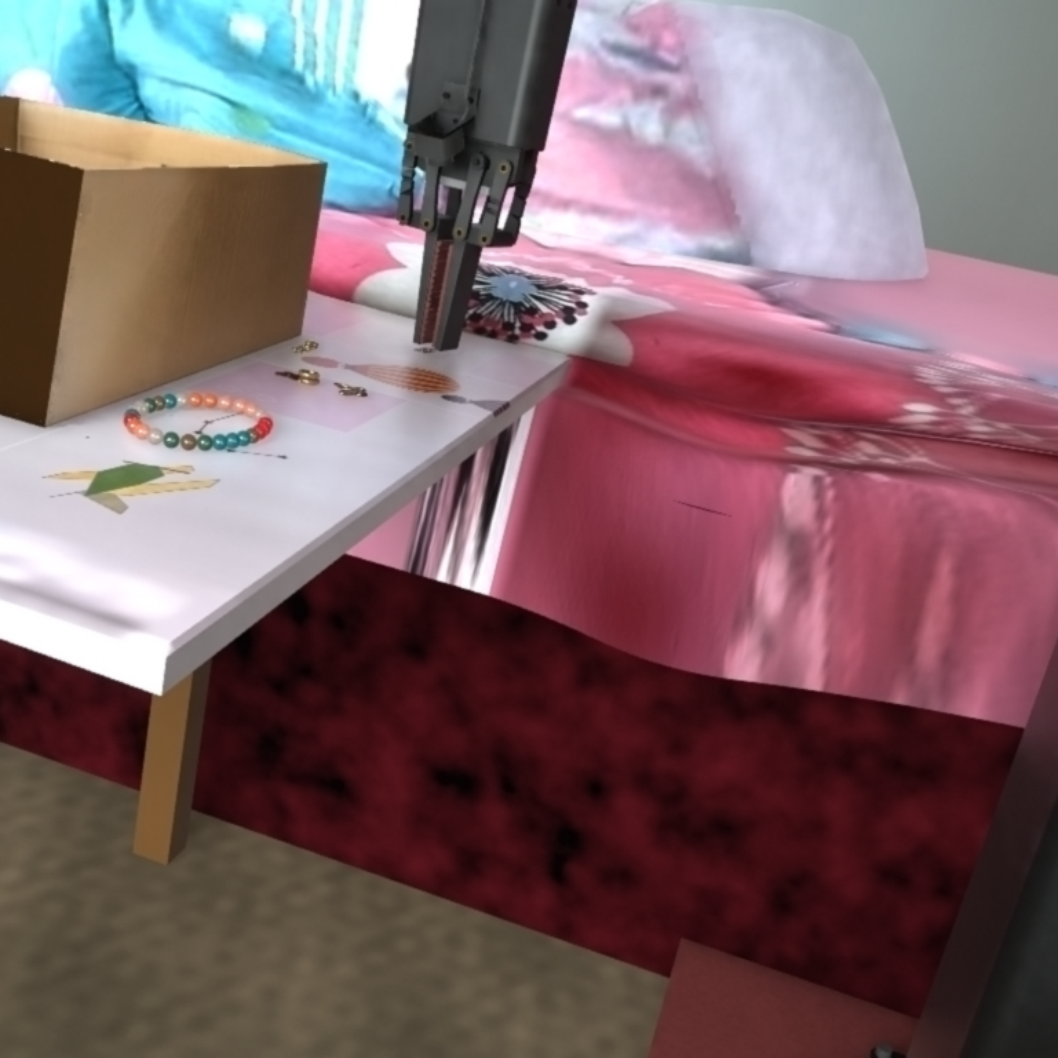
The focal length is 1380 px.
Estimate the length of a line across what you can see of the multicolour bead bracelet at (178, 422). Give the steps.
True size ≈ 7.5 cm
Endpoints: (124, 422), (272, 422)
Size in pixels = 272 - 124 = 148 px
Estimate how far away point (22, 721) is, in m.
1.163
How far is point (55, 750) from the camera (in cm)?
116.0
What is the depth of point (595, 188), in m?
1.416
